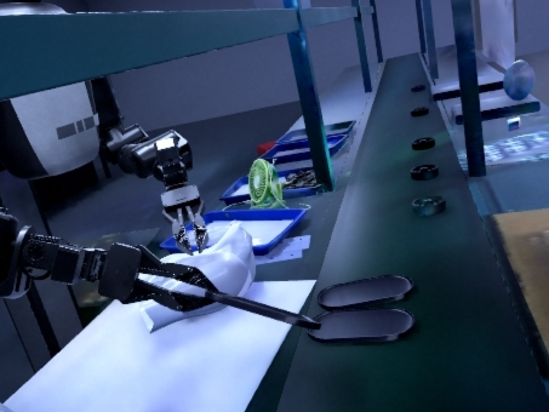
> Quick one: pixel (179, 147) or the green desk fan at (259, 171), which is farther out from the camera?
The green desk fan at (259, 171)
> Quick one: the blue plastic tray at (217, 215) or pixel (130, 255), which is farther out from the camera?
The blue plastic tray at (217, 215)
> Quick one: pixel (78, 312) or pixel (261, 285), which is farther out from the camera?
Pixel (78, 312)
> Quick one: pixel (218, 406) or pixel (196, 228), which is farther out from the camera?
Pixel (196, 228)
> What is the direct line distance between the blue plastic tray at (217, 215) and the green desk fan at (259, 171)? (Unit: cm)
~18.2 cm
